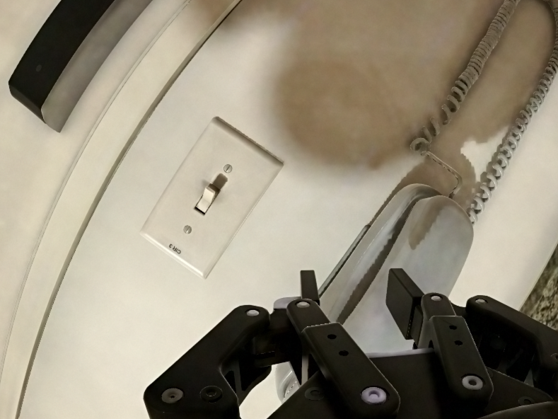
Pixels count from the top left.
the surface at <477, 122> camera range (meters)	0.26
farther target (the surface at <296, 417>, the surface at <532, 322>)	surface at <532, 322>
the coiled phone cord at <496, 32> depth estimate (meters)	0.24
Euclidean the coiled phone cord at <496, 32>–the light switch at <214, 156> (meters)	0.30
